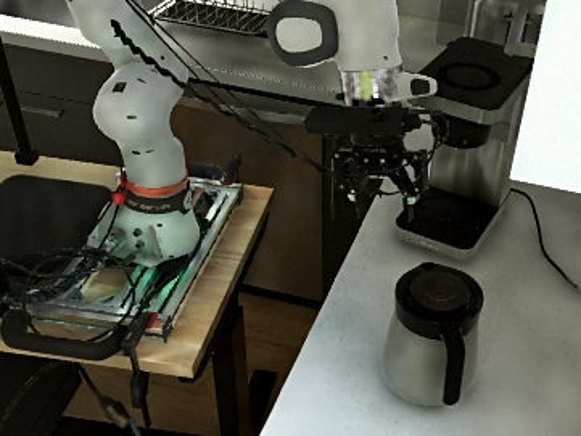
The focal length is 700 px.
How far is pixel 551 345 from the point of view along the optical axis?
1.147 metres

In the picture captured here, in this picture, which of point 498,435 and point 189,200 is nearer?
point 498,435

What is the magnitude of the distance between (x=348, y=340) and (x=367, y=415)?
0.163 meters

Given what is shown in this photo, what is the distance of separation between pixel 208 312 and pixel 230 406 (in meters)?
0.438

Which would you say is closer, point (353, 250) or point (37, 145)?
point (353, 250)

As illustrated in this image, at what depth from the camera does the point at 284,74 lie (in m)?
2.025

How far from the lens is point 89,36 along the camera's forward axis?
1.244m

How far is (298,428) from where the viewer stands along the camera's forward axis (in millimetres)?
1031

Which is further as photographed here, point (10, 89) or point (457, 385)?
point (10, 89)

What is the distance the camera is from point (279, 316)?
254.9 centimetres

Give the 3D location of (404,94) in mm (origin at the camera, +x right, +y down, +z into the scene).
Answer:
(158, -169, 956)

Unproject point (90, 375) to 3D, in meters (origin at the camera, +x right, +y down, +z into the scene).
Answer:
(-0.629, 0.513, 2.353)

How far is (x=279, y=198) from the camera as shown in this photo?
224.8 cm

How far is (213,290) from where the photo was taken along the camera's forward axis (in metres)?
1.467

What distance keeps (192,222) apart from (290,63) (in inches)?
22.99

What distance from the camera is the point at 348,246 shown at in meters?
2.249

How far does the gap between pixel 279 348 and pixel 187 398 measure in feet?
1.143
